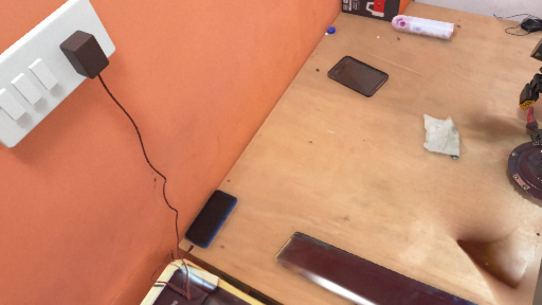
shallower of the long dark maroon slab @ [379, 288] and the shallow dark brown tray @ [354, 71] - The long dark maroon slab
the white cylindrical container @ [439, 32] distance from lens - 1343 millimeters
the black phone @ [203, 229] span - 164 millimeters
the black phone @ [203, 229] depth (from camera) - 1051 millimeters
